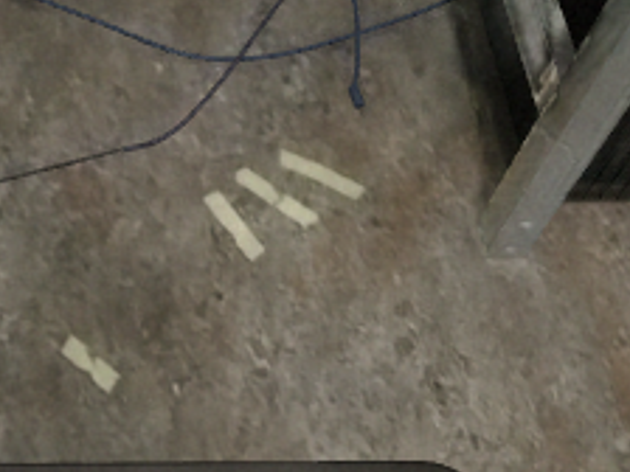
Prompt: Please tell me the depth of the surface at <68, 293> as seen from the camera. Report lengths in cm. Tell me briefly.
Response: Approximately 115 centimetres.

Prompt: I want the one farther from the camera, the surface at <403, 192> or the surface at <172, 422>. Answer in a sentence.
Response: The surface at <403, 192> is further away.

Prompt: The surface at <600, 49> or the surface at <302, 293>: which one is farther away from the camera? Answer in a sentence.
Response: I'd go with the surface at <302, 293>.

Prompt: Verify: the surface at <375, 282> has smaller depth from the camera than the surface at <414, 46>. Write 1 for yes and 0 for no.
Response: 1

Prompt: Determine the distance from the surface at <414, 46> to the surface at <600, 49>. Report lengths in cm. Tell me briefly.
Response: Somewhere around 46 centimetres.

